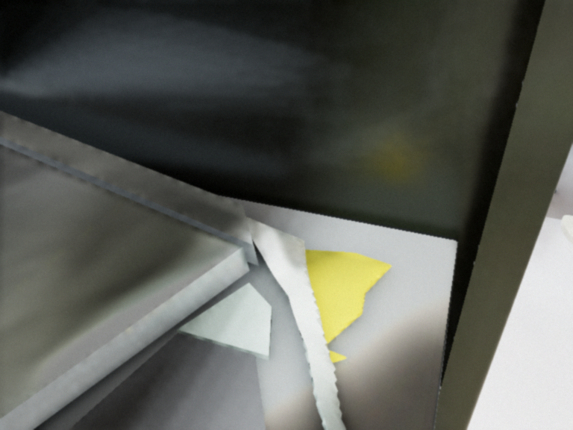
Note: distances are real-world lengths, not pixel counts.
Find the distance between the point at 9,166 and the point at 451,251.
=> 0.170 m
If I drew a straight line from the point at 511,20 to the point at 231,346, how long would it be?
=> 0.115 m
Answer this for the image: the point at 451,251 closer to the camera than the point at 231,346? Answer yes or no.
=> no
How far does the point at 9,166 lie from the point of view of this shot?
=> 0.168 m
Which has more distance from the camera: the point at 550,279 or the point at 154,175?
=> the point at 550,279
